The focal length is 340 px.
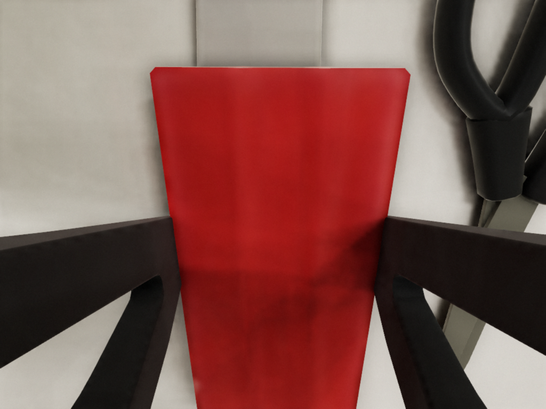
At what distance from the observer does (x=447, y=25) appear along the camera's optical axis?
62mm

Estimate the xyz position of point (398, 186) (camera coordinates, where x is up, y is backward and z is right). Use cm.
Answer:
(0.4, -8.1, 2.9)

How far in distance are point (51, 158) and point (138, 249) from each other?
0.139 feet

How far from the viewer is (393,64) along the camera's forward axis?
0.071 meters

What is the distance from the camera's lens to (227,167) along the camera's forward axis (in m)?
0.064

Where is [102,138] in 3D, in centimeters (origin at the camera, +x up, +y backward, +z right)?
(1.5, -7.6, -3.8)

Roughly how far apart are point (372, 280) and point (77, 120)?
0.073 m

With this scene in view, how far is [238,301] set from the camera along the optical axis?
7.7cm

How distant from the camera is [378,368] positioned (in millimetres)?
102

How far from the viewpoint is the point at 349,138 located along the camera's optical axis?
61 millimetres

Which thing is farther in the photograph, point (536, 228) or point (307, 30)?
point (536, 228)

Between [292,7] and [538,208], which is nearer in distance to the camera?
[292,7]

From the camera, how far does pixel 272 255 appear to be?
7.2 centimetres

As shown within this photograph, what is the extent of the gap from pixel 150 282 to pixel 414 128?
0.064 metres

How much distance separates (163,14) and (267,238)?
0.160ft

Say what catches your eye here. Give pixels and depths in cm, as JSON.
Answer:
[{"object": "red handled scraper", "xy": [257, 269], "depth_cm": 7.3}]

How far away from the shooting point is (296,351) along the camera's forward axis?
0.083 m
